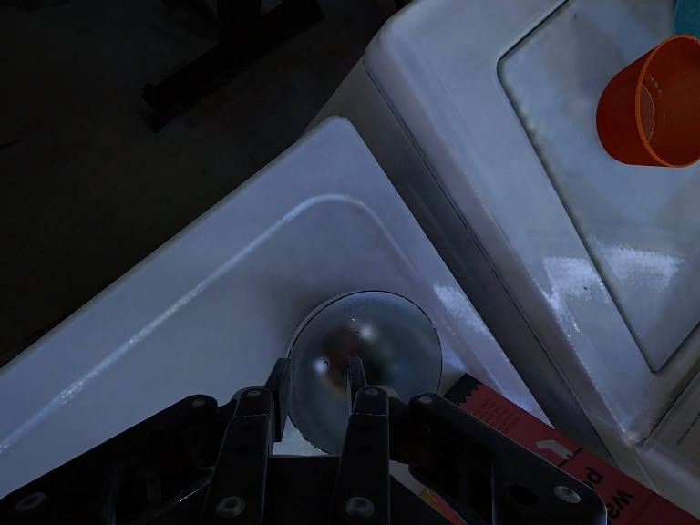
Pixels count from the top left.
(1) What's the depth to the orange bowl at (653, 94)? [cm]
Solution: Approx. 37.9 cm.
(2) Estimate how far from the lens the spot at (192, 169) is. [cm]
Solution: Approx. 104.9 cm.
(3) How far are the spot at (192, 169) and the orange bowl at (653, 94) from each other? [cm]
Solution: Approx. 107.7 cm.
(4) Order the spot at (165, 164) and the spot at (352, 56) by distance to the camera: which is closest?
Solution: The spot at (165, 164).
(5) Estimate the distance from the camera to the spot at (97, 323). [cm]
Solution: Approx. 22.1 cm.
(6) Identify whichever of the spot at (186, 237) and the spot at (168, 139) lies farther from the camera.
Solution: The spot at (168, 139).
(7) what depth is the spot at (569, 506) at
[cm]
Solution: Approx. 7.3 cm.
